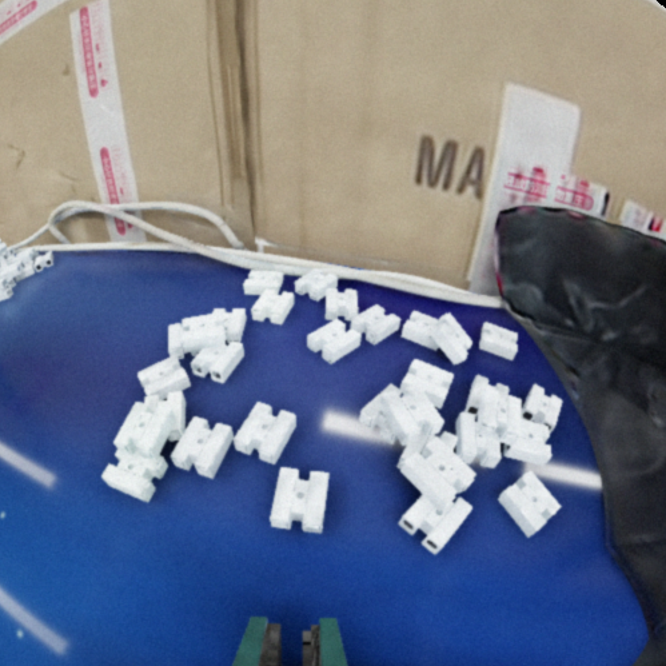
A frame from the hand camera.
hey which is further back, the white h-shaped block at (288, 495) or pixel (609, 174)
Pixel (609, 174).
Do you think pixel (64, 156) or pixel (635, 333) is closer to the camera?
Pixel (635, 333).
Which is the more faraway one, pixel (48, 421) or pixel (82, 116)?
Pixel (82, 116).
